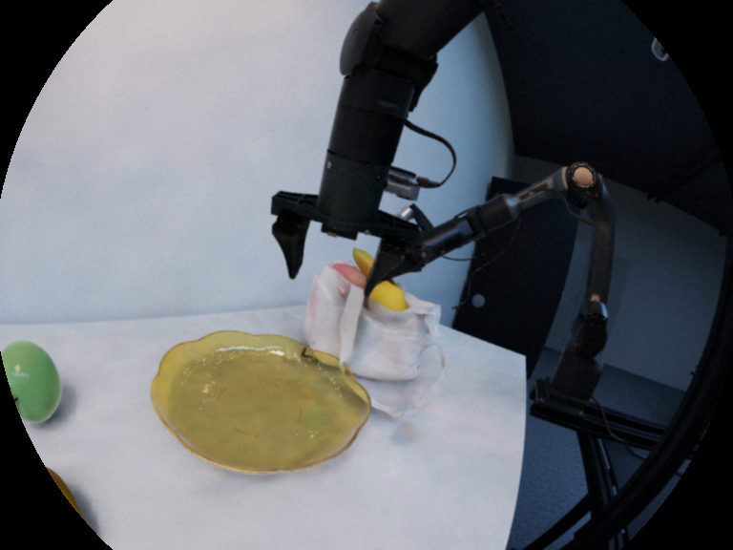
camera to the amber glass plate at (288, 400) distance pls
(Unit: millimetres)
~285 millimetres.
I'm trying to figure out how much farther back point (534, 468) is than the white cloth bag at (355, 319). Any idea, in millimetres?
~581 millimetres.
What's the depth to point (420, 309), in millimetres?
~388 millimetres.
Is point (564, 378) more remote from the camera than point (336, 191)? Write 1 for yes and 0 for no.
1
Can you tell how far point (473, 410) is from the camera, in millimetres?
~351 millimetres.
From this vantage point, how far off is point (334, 460), in millimetres?
~213 millimetres.
Tell me how far into the scene point (391, 261) sits, measured from the camera. (Unit: millimetres)
~234 millimetres.
